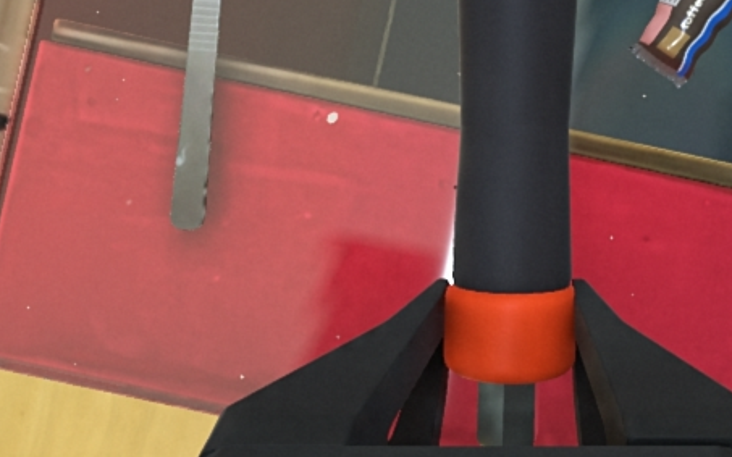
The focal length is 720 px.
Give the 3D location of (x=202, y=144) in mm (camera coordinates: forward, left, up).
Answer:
(245, 48, 28)

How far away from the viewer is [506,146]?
0.145 metres

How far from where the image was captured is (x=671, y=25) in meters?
0.200

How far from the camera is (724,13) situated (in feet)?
0.648

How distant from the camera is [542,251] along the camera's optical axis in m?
0.146

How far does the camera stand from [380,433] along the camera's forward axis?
113 millimetres

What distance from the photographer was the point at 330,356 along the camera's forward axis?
12.4 centimetres

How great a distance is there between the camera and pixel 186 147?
246 mm

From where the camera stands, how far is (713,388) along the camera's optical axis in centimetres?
9.8

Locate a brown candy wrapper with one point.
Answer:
[697, 2]

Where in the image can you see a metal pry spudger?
[194, 120]
